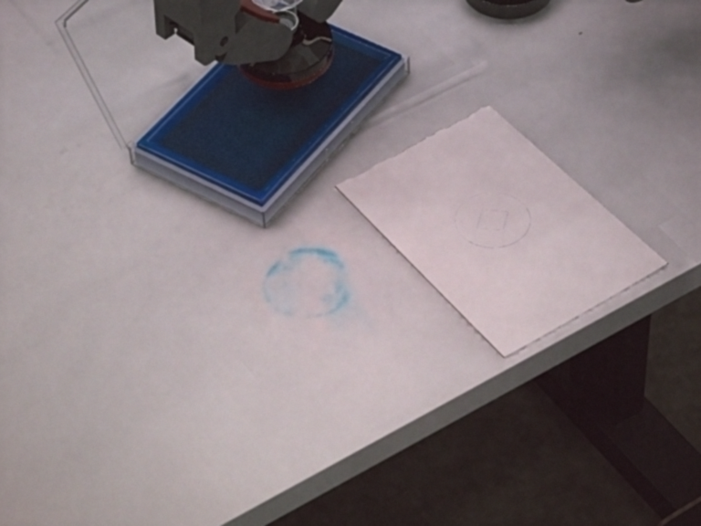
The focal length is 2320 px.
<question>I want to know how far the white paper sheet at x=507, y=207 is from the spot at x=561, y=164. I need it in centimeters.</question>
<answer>4 centimetres or so.</answer>
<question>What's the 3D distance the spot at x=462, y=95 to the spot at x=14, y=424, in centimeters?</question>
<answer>About 31 centimetres apart.</answer>
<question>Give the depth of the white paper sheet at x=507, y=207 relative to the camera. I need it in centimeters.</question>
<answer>Looks like 121 centimetres.</answer>
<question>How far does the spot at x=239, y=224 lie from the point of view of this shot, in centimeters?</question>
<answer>I'd estimate 121 centimetres.</answer>
